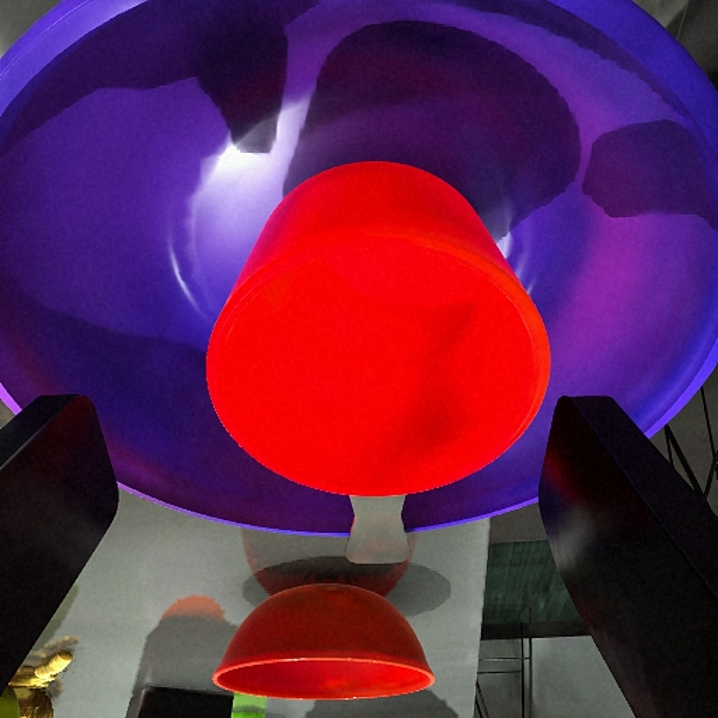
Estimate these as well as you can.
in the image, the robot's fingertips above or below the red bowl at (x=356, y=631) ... above
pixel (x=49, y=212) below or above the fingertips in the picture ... above
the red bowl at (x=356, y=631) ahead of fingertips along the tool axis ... 10.2 centimetres
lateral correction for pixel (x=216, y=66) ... left
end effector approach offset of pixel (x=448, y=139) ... 4.8 centimetres
